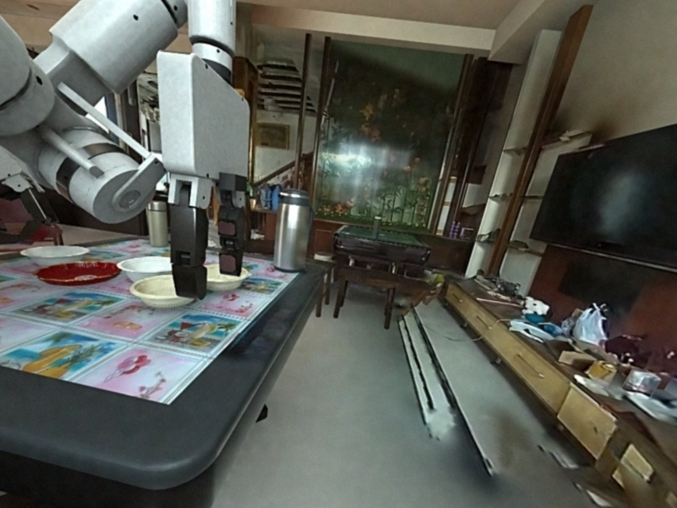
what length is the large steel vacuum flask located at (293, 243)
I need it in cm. 28.6 centimeters
